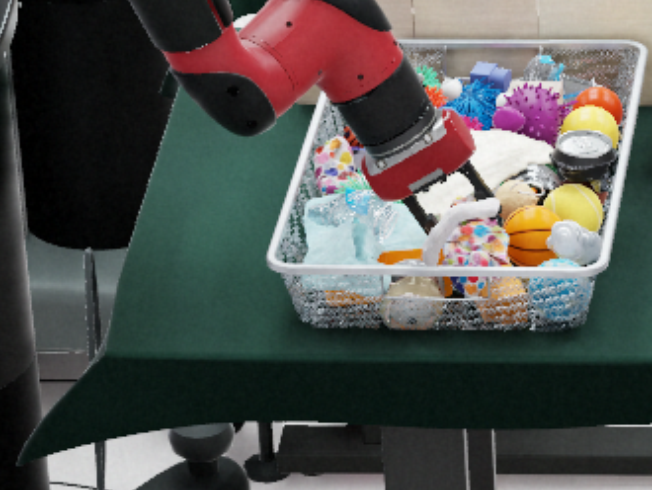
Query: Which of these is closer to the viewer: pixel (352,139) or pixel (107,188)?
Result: pixel (352,139)
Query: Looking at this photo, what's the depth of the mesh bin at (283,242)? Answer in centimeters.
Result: approx. 431cm
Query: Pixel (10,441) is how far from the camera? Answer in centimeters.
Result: approx. 469cm
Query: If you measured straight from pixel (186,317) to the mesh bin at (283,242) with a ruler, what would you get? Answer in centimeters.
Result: approx. 12cm
